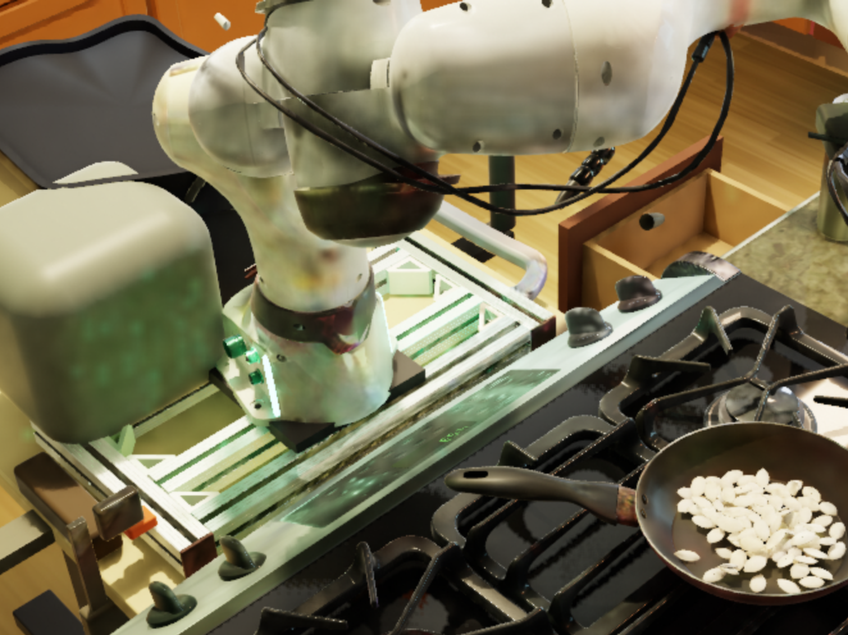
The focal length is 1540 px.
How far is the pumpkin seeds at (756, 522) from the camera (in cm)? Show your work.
Real size ≈ 11.2 cm
Edges: (677, 509), (814, 533)
Apparent size = √((814 − 677)² + (533 − 509)²) = 139 px
Depth = focal length × real size ÷ apparent size = 1540 × 11.2 ÷ 139 = 124.1 cm
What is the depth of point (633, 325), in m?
1.578
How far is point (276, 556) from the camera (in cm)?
138.0
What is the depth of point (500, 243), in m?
1.808
